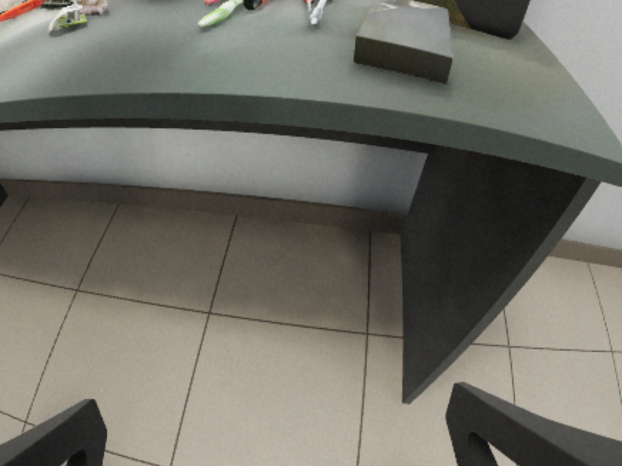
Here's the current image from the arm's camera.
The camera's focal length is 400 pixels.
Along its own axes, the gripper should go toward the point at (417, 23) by 13.8 centimeters right and 16.4 centimeters up.
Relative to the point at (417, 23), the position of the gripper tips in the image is lower.
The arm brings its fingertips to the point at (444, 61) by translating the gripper 14.0 centimeters right, 12.1 centimeters up and 22.8 centimeters forward.
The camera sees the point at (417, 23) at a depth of 31.0 centimeters.
